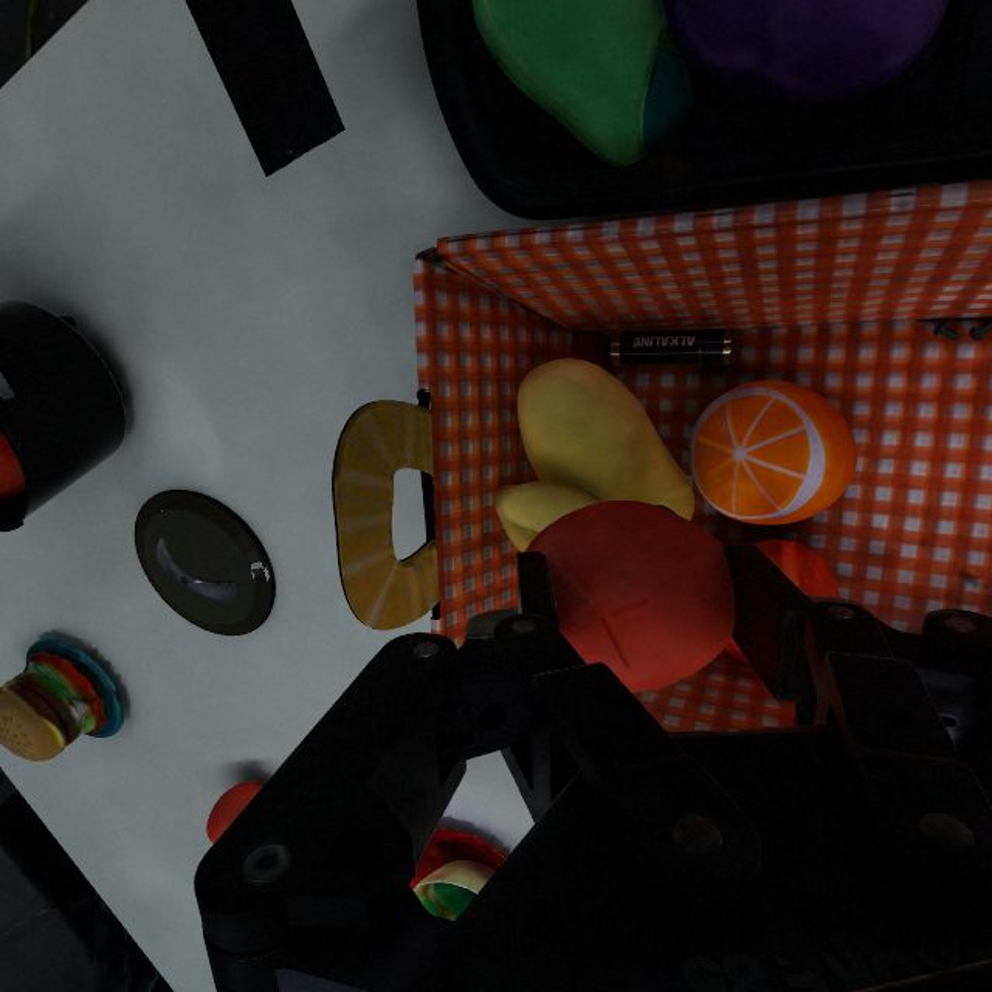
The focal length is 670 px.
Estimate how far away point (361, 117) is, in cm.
29.8
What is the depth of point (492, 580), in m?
0.267
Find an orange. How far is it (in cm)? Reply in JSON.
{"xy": [800, 434], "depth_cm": 22.7}
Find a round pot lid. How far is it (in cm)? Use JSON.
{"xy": [202, 558], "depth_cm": 43.4}
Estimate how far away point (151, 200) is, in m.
0.351
